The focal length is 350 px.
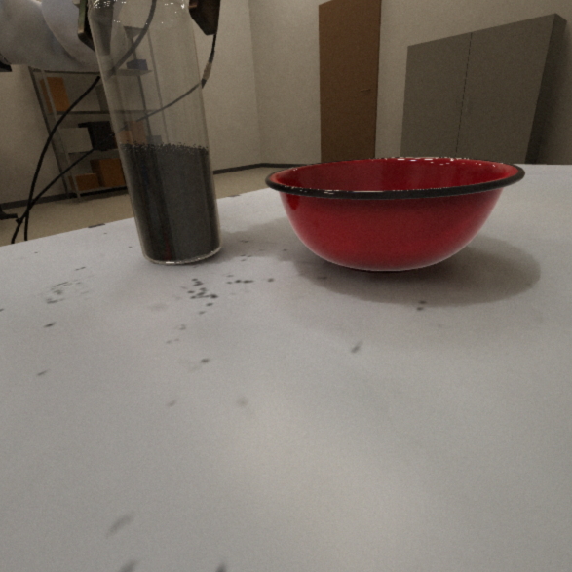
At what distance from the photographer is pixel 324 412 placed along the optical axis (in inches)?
4.71

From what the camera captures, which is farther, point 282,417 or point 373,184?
point 373,184

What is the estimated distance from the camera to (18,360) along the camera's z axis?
157 millimetres

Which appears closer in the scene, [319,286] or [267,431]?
[267,431]

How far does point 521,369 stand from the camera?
0.13 m

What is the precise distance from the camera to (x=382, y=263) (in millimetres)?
201

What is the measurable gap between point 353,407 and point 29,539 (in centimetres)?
9.6

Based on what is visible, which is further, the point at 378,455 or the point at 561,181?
the point at 561,181

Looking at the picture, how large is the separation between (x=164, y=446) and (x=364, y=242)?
0.448 feet

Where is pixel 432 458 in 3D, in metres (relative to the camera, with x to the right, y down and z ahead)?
(0.042, 0.049, 0.102)

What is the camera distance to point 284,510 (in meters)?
0.09

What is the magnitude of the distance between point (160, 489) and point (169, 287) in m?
0.14

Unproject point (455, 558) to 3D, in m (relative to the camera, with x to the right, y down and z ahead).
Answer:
(0.037, 0.060, 0.079)

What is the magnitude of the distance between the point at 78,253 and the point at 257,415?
259 millimetres

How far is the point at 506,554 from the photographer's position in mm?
80

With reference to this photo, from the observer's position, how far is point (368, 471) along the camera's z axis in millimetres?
99

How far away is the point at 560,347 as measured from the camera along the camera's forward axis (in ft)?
0.48
